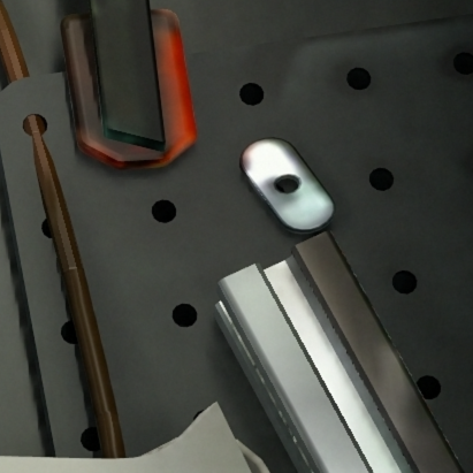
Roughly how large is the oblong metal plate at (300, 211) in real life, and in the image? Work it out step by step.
Real size ~ 2.6 cm
Edge pixels: (254, 141), (320, 230)
Size in pixels = sqrt((320 - 254)**2 + (230 - 141)**2) = 111 px
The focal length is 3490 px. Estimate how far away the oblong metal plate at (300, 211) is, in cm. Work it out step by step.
Depth = focal length * real size / size in pixels = 3490 * 2.6 / 111 = 81.7 cm
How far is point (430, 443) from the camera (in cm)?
74.3
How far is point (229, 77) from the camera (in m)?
0.800
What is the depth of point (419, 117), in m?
0.799
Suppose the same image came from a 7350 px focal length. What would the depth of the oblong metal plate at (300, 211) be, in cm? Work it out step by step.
Depth = focal length * real size / size in pixels = 7350 * 2.6 / 111 = 172.2 cm
